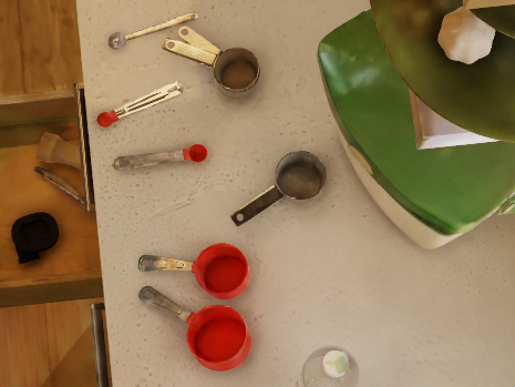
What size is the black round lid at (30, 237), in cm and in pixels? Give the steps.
Real size ≈ 6.3 cm
Edge pixels: (13, 242), (58, 230)
Size in the image = √((58 - 13)² + (242 - 230)²) = 47 px
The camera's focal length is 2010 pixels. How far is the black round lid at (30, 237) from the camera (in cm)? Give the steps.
Distance = focal length × real size / size in the image = 2010 × 6.3 / 47 = 269.4 cm
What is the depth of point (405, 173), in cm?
221.1
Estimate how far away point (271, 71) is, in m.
2.478
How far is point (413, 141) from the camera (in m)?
2.215
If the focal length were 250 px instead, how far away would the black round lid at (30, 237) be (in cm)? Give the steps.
Distance = focal length × real size / size in the image = 250 × 6.3 / 47 = 33.5 cm
